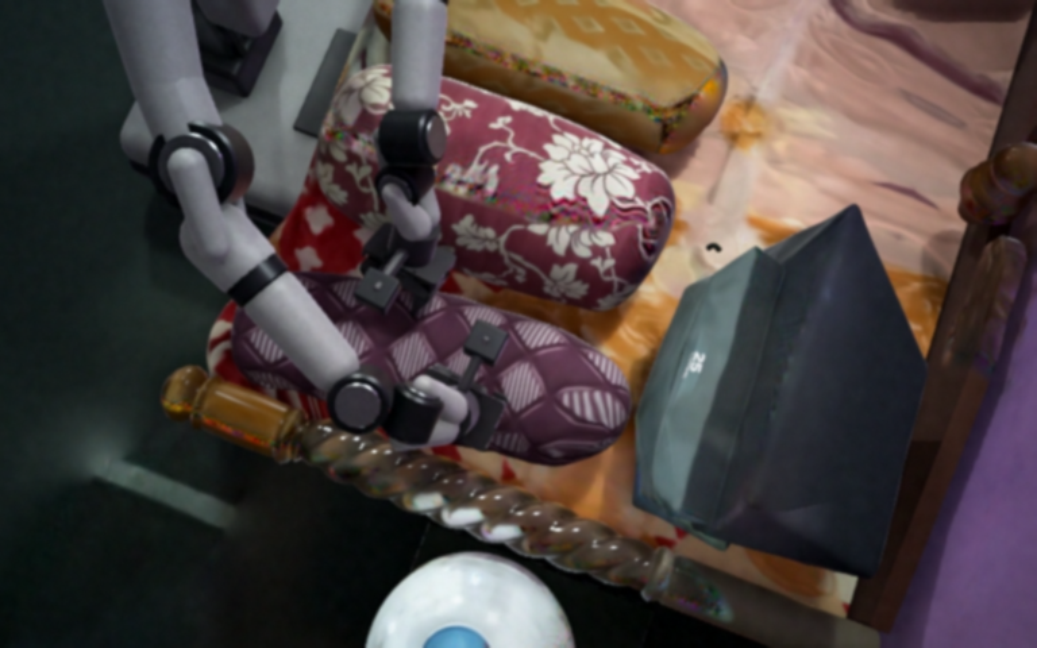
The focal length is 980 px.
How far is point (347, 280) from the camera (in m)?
1.29
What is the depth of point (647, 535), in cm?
132.7
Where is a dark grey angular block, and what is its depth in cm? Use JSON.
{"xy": [762, 427], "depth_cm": 107.7}
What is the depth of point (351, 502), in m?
1.76
